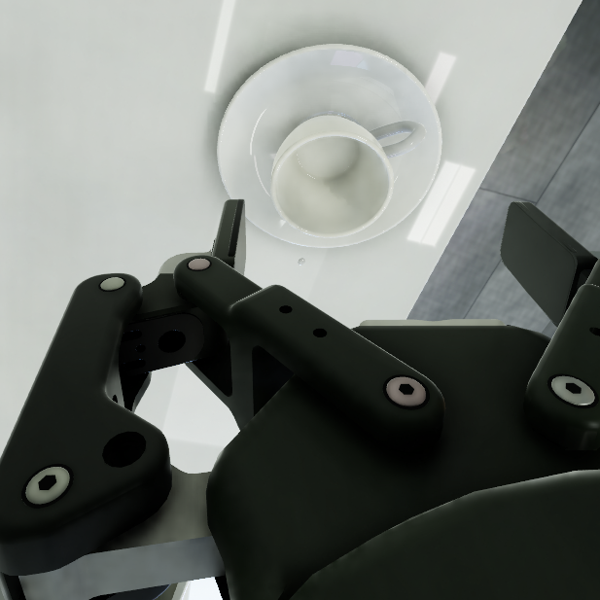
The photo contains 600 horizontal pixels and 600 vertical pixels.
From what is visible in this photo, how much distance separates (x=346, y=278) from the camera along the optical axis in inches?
14.15

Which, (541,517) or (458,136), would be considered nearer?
(541,517)

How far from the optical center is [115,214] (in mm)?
316

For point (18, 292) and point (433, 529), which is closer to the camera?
point (433, 529)

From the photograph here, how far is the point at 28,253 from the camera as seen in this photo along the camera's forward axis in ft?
1.10

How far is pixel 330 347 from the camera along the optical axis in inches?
3.44

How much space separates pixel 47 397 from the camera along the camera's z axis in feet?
0.28

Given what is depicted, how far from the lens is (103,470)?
0.07 meters

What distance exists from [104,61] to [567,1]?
0.821 ft

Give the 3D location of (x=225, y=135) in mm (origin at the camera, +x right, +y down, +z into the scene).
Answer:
(-43, -94, 262)

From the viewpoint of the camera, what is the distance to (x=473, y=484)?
0.08m

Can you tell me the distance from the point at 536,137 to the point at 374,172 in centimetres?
118.5

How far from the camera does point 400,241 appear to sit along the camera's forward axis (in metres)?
0.34

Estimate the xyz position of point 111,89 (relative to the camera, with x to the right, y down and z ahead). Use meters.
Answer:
(-0.108, -0.121, 0.259)

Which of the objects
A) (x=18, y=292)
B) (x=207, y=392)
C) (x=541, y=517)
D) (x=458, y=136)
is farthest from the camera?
(x=207, y=392)

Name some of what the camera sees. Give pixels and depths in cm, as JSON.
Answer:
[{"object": "small white espresso cup", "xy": [320, 200], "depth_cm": 28.2}]

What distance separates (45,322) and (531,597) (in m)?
0.40

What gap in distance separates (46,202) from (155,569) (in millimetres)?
289
